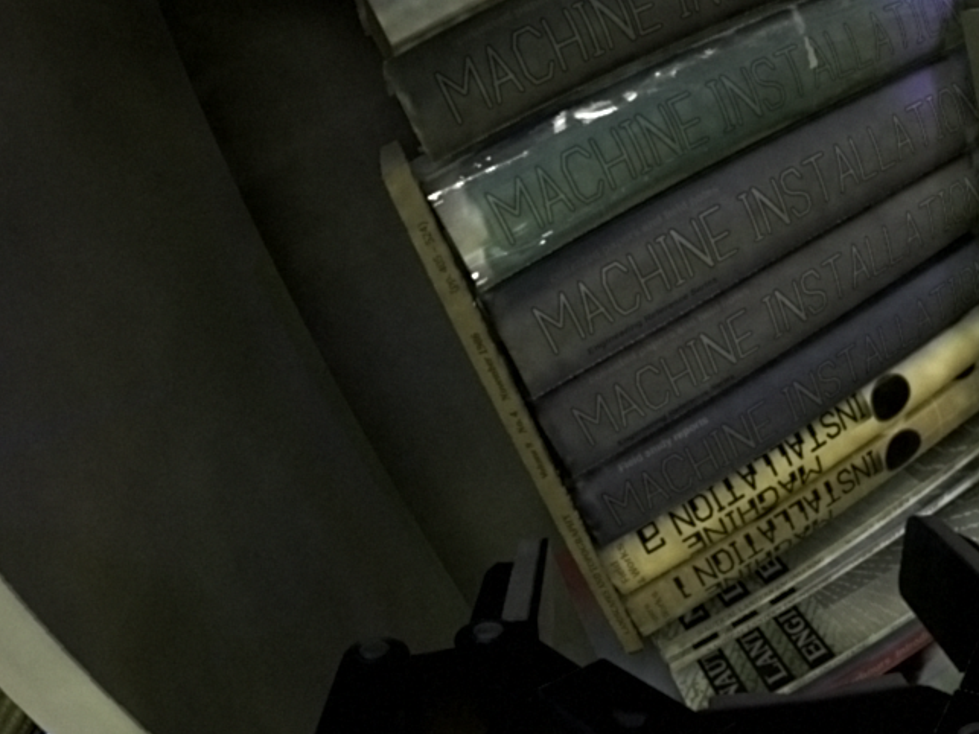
Horizontally, the thin book at (573, 533) is offset from the gripper to the left.
To line up on the grey volume at (533, 37), the camera view shows the gripper should go up.
To point straight at point (763, 230), the robot's hand shifts in its camera picture up.
For the tool tip to get to point (227, 37), move it 23.3 cm to the left, 19.9 cm up and 17.7 cm forward.
Measured along the approach axis, the fingertips are short of the grey volume at (533, 37) by 5.7 cm.
With respect to the fingers, the grey volume at (533, 37) is located on the left.
